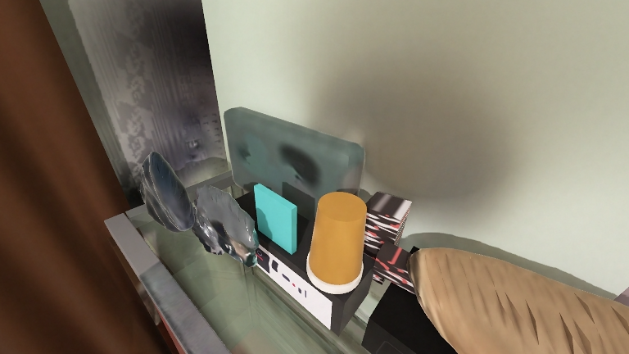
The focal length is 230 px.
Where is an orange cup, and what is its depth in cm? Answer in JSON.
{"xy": [334, 223], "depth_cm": 32.4}
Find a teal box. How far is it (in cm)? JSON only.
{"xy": [274, 208], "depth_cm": 42.3}
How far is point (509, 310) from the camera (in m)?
0.273
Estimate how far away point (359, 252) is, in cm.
36.0
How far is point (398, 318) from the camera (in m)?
0.366
